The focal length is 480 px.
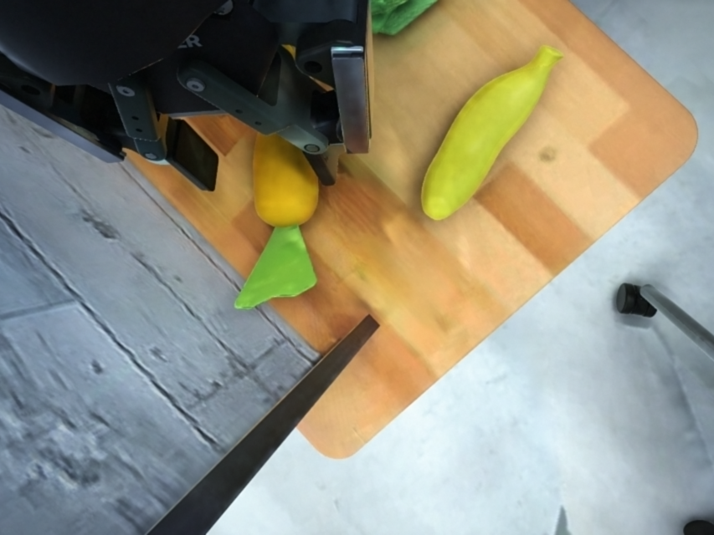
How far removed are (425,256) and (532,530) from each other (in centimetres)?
81.7

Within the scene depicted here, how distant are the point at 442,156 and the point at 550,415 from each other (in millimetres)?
737

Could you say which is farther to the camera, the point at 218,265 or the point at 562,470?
the point at 562,470

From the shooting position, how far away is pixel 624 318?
0.79m

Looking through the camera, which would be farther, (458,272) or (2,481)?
(458,272)

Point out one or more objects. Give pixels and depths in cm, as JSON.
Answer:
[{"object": "yellow banana", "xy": [453, 175], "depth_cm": 24.0}, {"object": "orange carrot", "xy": [290, 262], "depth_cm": 26.3}]

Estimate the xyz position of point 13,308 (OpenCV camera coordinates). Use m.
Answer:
(-0.128, 0.015, 0.180)

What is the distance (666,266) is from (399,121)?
0.69 meters

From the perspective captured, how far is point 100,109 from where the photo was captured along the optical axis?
21.4 cm

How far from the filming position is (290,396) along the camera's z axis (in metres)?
0.18

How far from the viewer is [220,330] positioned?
0.26 metres

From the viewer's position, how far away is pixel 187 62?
0.15 meters

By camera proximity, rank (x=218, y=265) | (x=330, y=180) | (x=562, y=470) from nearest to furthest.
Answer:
1. (x=330, y=180)
2. (x=218, y=265)
3. (x=562, y=470)

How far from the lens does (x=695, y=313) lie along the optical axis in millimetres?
765

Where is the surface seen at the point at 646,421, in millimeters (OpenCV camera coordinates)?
(491, 262, 803)

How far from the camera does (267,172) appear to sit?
266mm

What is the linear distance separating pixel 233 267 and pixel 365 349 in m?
0.10

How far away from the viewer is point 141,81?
0.529ft
